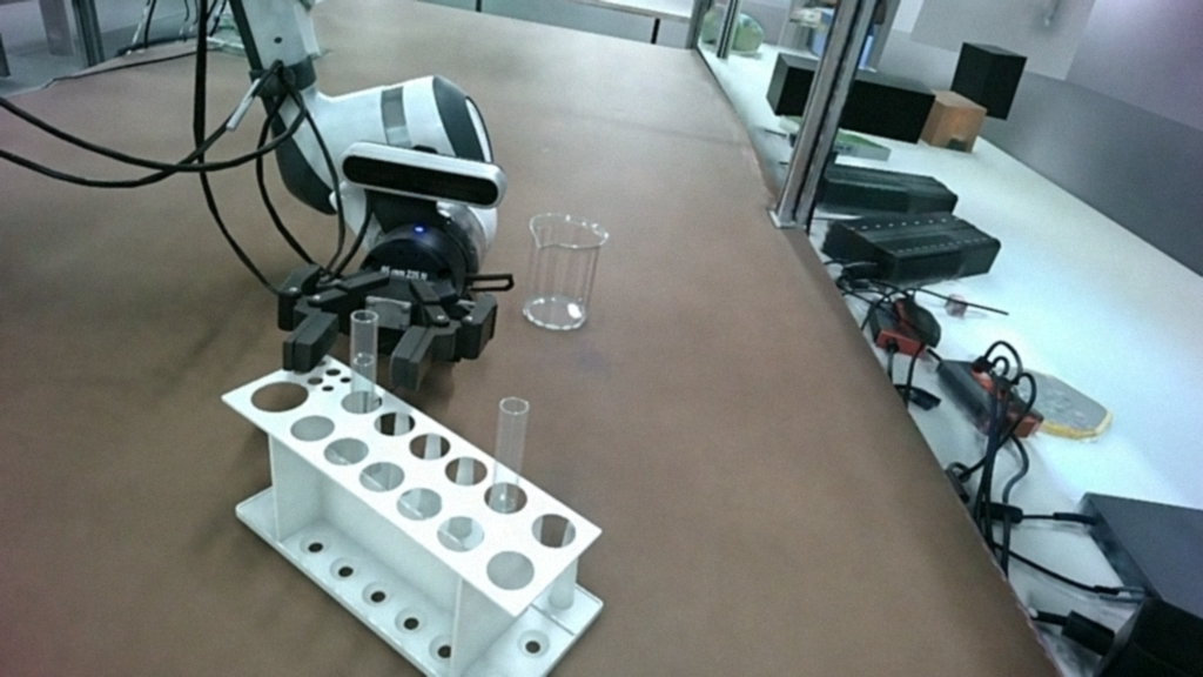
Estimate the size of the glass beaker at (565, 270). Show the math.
Physical size ≈ 11.8 cm
Edges: (560, 328), (570, 215)
Apparent size = √((570 - 560)² + (328 - 215)²) = 113 px
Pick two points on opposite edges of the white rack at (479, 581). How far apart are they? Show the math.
Physical size ≈ 21.2 cm
Edges: (269, 439), (573, 642)
Apparent size = √((573 - 269)² + (642 - 439)²) = 366 px
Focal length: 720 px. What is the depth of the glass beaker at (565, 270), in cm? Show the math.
Depth = focal length · physical size / apparent size = 720 · 11.8 / 113 = 75.2 cm
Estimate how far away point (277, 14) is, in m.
0.559
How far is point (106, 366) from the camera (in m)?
0.565
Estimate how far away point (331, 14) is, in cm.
193.6
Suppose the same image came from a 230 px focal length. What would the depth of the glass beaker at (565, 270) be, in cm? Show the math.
Depth = focal length · physical size / apparent size = 230 · 11.8 / 113 = 24.0 cm
